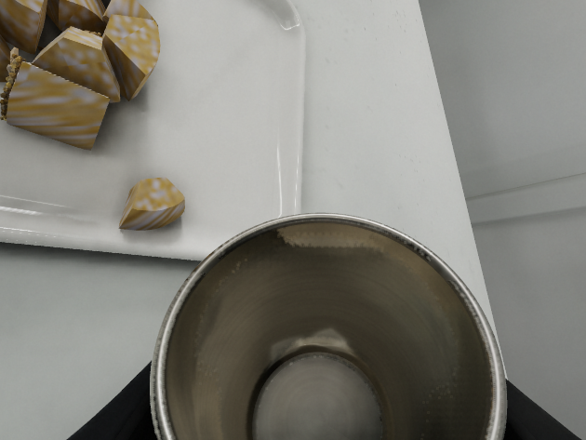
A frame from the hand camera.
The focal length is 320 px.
What's the 3D distance the surface at x=433, y=223 to the surface at x=307, y=275? Tell me briefly. Around 25.8 centimetres.
The surface at x=433, y=223 nearer to the lens than the surface at x=307, y=275? No
If I'm looking through this camera, how far away is the surface at x=519, y=14? Tell me briefly. I'd estimate 65.1 centimetres.
distance camera the surface at x=309, y=338
Tell me briefly. Maybe 13.0 centimetres.
Could you estimate how far the surface at x=67, y=36 is from the camera? Tell me briefly. Its depth is about 12.0 centimetres.
